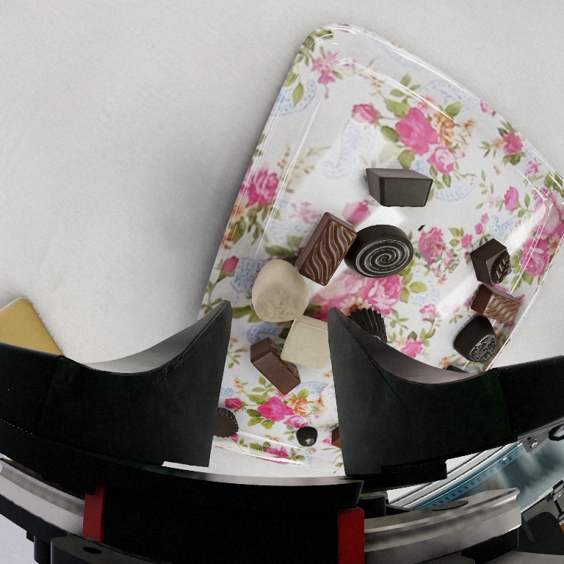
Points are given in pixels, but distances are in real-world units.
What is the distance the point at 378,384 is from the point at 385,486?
29 mm

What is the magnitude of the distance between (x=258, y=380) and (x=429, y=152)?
178 millimetres

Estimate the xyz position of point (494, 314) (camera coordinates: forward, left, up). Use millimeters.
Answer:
(155, -139, -21)

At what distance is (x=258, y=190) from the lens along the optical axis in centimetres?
13.9

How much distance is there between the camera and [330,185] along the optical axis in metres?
0.14

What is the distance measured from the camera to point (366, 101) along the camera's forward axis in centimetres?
12.7

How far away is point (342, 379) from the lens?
11.1 cm

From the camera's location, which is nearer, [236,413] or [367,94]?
[367,94]

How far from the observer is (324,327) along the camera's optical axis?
0.16 metres

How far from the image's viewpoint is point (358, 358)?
0.09 meters

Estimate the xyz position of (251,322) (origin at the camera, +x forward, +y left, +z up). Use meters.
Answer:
(0.175, 0.018, -0.025)

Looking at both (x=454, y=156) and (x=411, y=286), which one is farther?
(x=411, y=286)

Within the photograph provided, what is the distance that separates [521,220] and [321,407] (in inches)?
7.65

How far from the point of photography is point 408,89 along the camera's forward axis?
122 mm

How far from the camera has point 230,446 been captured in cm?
20.8

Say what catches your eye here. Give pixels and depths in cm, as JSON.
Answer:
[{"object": "brown bar chocolate", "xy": [319, 258], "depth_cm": 14.5}, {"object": "dark oval chocolate", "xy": [366, 253], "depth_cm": 14.2}, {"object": "cream chocolate", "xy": [269, 288], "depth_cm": 14.4}]

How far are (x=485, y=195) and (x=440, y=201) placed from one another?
0.03 metres

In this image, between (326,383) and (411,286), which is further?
(326,383)
